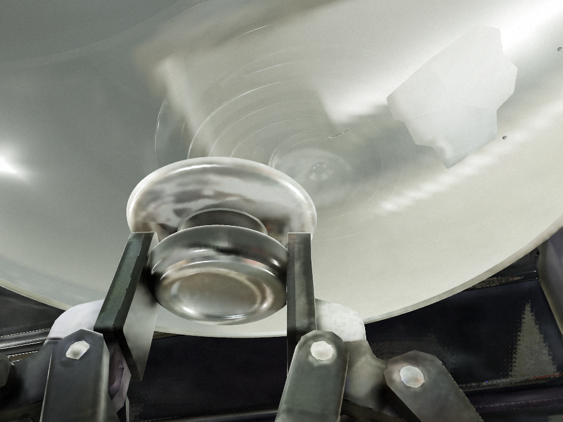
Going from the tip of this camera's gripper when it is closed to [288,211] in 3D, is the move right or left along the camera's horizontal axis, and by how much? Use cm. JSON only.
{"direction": "right", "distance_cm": 2.0}

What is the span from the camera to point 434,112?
11.9 centimetres

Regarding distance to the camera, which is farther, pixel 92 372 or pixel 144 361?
pixel 144 361

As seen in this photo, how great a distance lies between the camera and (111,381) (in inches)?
4.18

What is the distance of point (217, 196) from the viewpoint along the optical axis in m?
0.131

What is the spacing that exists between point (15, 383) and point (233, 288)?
0.180ft

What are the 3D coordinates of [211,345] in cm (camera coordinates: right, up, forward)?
(-6.4, -12.3, 42.3)

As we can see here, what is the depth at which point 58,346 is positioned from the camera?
10.2 cm

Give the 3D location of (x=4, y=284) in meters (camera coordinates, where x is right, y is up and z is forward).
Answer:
(-0.128, -0.034, 0.214)

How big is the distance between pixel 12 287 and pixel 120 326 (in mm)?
139

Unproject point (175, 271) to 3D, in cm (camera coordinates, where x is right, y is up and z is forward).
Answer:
(-2.7, -1.6, 12.0)

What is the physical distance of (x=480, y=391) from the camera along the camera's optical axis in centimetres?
33.6

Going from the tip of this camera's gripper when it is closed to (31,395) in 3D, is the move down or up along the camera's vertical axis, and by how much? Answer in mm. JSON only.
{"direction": "down", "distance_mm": 26}

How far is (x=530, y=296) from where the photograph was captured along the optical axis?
1.191 ft

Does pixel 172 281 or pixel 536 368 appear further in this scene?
pixel 536 368

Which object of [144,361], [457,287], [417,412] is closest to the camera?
[417,412]

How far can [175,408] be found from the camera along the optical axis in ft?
1.301

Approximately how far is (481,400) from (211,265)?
0.310 m

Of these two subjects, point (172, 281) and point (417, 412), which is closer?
point (417, 412)

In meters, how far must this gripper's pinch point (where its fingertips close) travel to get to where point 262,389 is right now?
0.274

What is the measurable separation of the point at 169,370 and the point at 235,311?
0.316 m

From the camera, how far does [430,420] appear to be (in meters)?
0.088

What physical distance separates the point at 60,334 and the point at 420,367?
83mm

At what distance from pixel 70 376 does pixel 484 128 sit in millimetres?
118

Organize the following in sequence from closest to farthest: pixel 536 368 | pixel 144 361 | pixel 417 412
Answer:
1. pixel 417 412
2. pixel 144 361
3. pixel 536 368

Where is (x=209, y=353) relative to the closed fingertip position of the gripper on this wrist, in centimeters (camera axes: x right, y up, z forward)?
(-4.7, -11.5, 27.4)

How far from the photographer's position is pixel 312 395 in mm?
92
